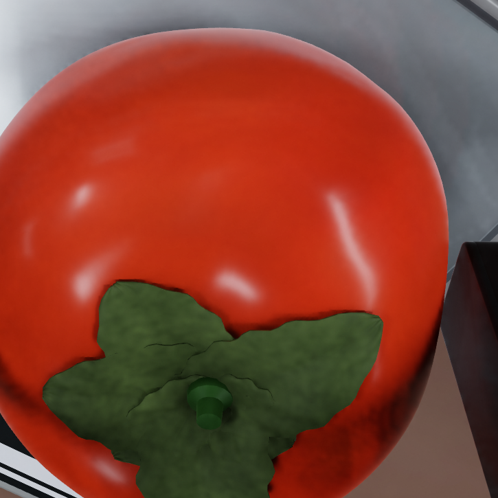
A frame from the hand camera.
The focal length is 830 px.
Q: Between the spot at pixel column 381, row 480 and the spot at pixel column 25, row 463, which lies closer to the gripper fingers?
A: spot at pixel column 25, row 463
